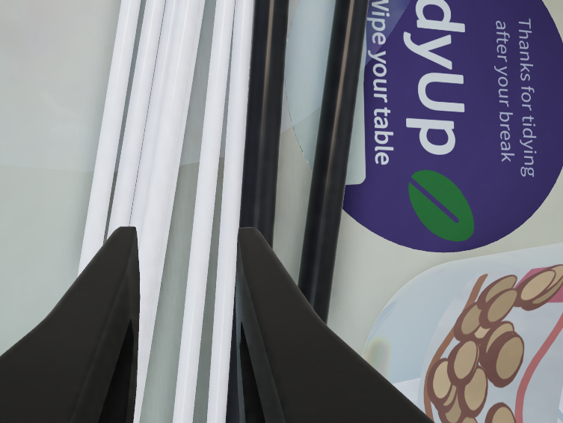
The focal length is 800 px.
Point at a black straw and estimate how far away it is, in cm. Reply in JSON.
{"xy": [339, 58], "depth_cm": 26.4}
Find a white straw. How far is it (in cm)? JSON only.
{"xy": [140, 84], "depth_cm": 24.7}
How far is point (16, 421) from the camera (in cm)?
7.3
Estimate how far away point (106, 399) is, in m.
0.115
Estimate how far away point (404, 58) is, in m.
0.283
